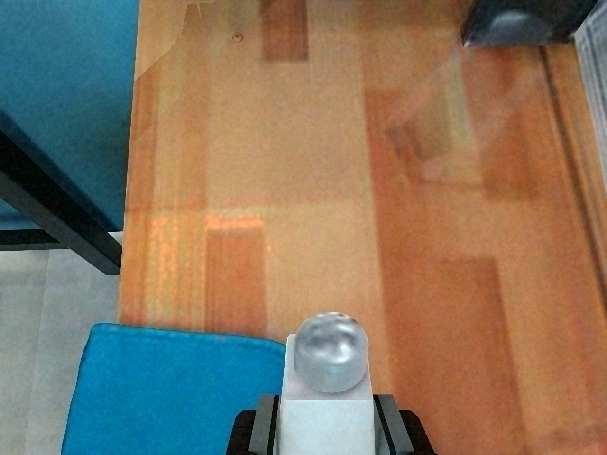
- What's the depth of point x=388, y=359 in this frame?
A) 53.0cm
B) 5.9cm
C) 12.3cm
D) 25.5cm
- D) 25.5cm
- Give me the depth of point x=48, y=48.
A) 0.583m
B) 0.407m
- B) 0.407m
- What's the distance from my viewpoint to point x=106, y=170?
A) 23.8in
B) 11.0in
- A) 23.8in
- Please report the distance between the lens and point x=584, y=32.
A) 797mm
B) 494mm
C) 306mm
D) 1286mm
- C) 306mm
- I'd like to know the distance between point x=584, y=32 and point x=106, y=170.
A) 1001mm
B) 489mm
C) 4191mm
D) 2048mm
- B) 489mm
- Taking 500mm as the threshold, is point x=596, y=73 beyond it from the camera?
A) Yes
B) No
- B) No
